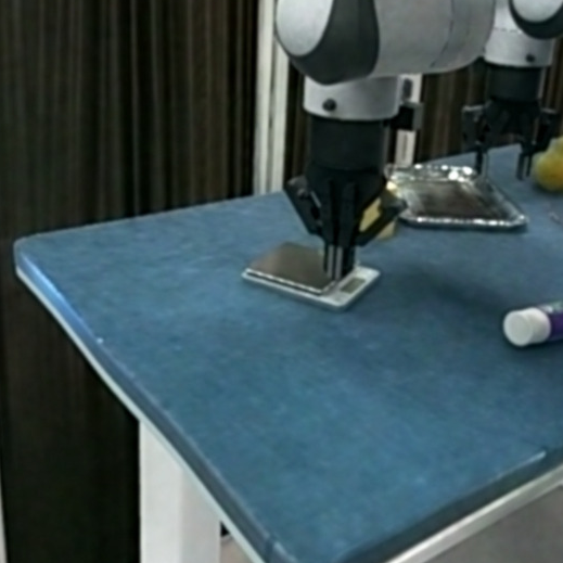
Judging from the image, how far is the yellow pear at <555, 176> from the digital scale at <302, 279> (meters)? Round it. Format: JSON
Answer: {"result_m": 0.56}
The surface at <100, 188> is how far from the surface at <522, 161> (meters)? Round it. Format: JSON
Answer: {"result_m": 0.61}
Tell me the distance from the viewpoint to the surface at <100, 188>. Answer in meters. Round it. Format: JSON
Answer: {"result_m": 1.05}
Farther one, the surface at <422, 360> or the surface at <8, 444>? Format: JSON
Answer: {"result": "surface at <8, 444>"}
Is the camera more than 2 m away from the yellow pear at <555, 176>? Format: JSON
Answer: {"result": false}
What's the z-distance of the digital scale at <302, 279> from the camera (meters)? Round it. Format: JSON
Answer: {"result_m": 0.82}
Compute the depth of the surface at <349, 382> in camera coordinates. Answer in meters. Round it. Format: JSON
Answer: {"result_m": 0.67}
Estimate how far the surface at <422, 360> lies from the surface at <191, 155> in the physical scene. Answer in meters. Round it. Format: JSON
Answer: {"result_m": 0.56}
